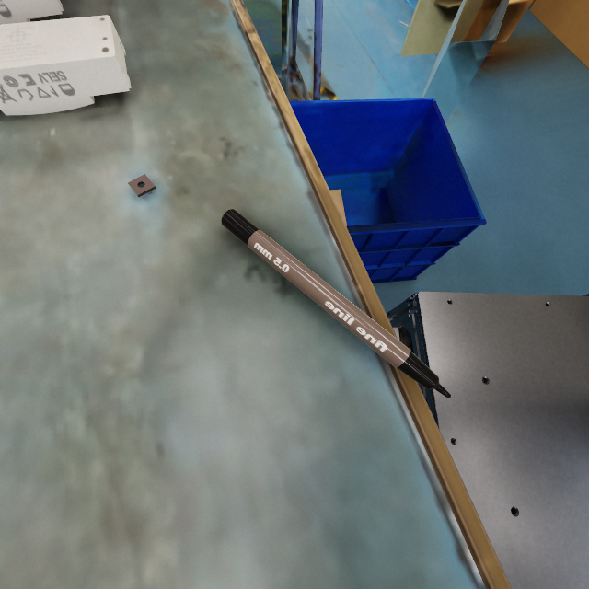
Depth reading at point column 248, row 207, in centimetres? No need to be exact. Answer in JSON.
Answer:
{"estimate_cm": 14}
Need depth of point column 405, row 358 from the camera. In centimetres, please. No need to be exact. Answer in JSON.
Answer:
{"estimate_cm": 11}
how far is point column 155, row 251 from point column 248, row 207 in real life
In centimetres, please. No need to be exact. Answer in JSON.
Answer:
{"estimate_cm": 5}
